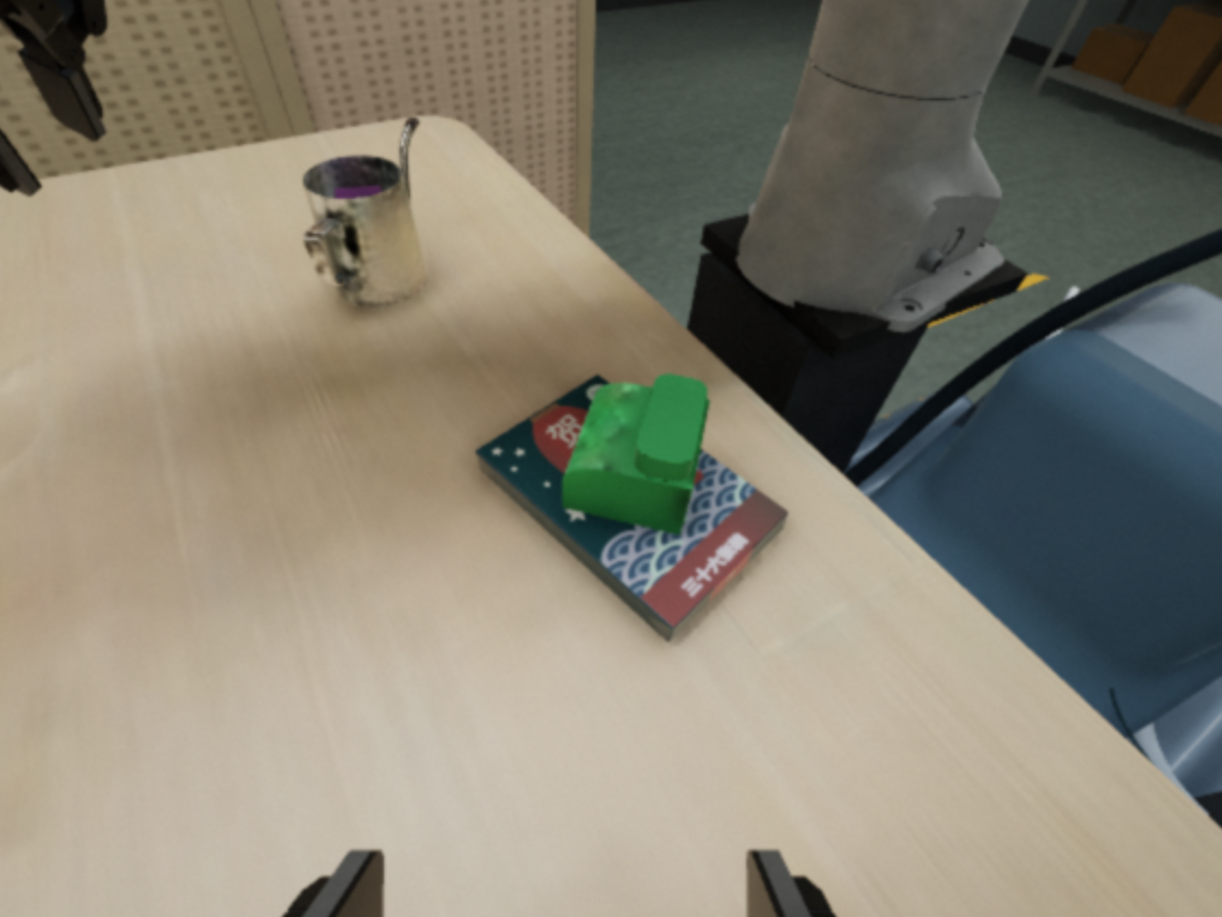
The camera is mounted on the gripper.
Could you tell me the width of the green block seen at (x=614, y=448)?
6.0cm
I'd like to know the distance between the green block seen at (x=614, y=448) and the silver metal pot seen at (x=361, y=243).
24.8cm
I want to know how far the silver metal pot seen at (x=361, y=243) is from the camera.
39.7cm
